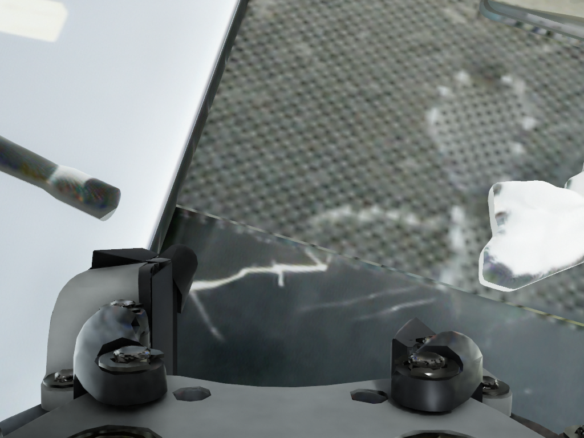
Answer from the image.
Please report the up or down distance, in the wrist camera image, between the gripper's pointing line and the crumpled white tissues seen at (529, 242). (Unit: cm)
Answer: 2.5 cm up
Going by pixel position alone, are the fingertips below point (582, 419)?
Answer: no
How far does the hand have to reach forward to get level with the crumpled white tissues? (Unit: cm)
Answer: 6.8 cm
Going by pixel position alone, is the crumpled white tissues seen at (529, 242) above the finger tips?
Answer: yes
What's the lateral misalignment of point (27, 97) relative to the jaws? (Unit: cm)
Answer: 12.1 cm left
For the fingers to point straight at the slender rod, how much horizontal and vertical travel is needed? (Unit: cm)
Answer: 8.4 cm left, then 5.0 cm up
